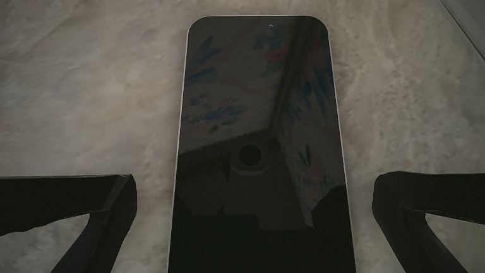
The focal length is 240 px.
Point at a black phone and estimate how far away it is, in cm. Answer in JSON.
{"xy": [279, 217], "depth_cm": 9.7}
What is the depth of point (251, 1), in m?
0.144
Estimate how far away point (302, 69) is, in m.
0.116
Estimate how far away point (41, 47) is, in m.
0.134
